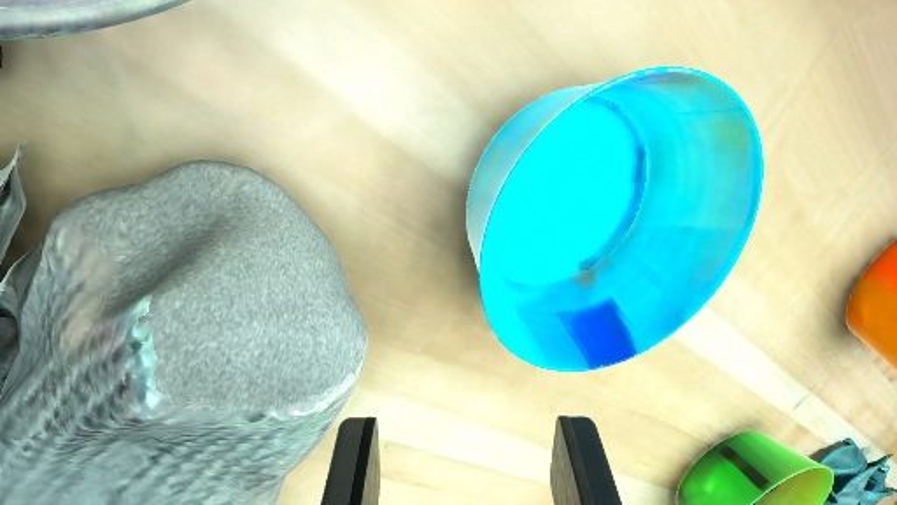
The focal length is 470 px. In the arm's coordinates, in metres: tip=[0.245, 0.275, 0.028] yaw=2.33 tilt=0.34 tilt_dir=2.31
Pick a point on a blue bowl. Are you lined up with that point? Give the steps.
Blue bowl: pixel (577, 199)
Spot straight below the gripper: (363, 225)
Gap right in the image ≈ 0.096 m
Gap up in the image ≈ 0.000 m
Image right, in the arm's axes = (cos(yaw), sin(yaw)) = (cos(2.33), sin(2.33)) = (-0.688, 0.725)
Image up, in the arm's axes = (-sin(yaw), cos(yaw)) = (-0.725, -0.688)
Move = gap right × image right + gap up × image up = 0.096 × (-0.688, 0.725) + 0.000 × (-0.725, -0.688) = (-0.066, 0.070) m
Goal = tip + move = (0.245, 0.275) + (-0.066, 0.070) = (0.179, 0.345) m
Distance to move = √((-0.066)² + 0.070²) = 0.096 m
Lined up (within 0.02 m)? 0.096 ≥ 0.02, so no
